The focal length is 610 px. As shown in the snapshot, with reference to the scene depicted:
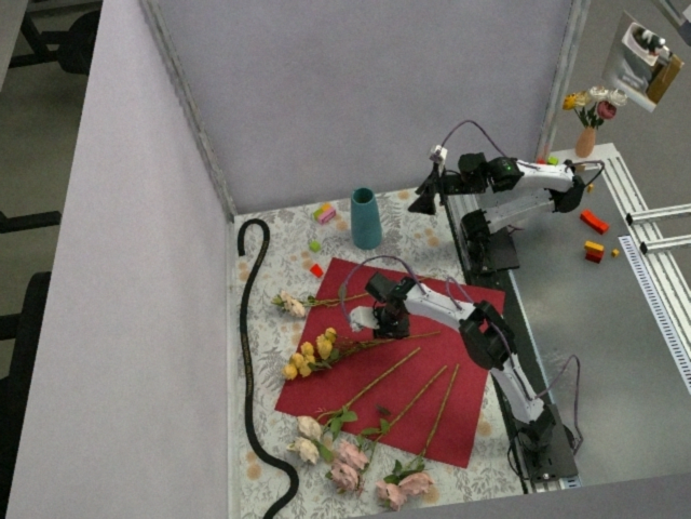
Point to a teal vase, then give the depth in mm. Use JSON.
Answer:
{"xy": [361, 229], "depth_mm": 1851}

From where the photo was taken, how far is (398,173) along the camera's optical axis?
203.9 centimetres

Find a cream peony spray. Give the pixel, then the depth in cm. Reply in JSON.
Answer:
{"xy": [300, 447], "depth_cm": 153.4}

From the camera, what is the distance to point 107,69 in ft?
3.736

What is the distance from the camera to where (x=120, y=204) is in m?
1.102

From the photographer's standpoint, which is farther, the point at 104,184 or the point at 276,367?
the point at 276,367

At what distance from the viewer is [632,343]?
5.495ft

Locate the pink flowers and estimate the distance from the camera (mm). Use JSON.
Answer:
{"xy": [395, 494], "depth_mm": 1446}

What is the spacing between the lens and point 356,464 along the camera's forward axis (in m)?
1.503

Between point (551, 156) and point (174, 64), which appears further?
point (551, 156)

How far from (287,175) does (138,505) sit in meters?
1.218

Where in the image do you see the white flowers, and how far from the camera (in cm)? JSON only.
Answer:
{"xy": [284, 302], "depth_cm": 177.6}

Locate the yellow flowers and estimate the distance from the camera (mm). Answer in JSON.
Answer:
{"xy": [308, 367], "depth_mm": 1668}

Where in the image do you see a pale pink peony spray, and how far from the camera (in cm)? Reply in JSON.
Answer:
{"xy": [347, 480], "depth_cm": 147.5}

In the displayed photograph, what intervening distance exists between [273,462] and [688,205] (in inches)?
57.50

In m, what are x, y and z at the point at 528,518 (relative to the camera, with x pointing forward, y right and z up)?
(0.699, 0.211, -0.299)

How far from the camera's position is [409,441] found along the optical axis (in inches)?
62.10

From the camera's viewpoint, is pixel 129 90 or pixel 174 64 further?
pixel 174 64

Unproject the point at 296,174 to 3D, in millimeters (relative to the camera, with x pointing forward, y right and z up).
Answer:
(1987, -161, 278)

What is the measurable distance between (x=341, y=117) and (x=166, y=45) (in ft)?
1.757

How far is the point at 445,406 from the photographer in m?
1.624

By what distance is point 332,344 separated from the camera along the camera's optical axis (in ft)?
5.495

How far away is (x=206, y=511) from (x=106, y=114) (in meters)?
0.873
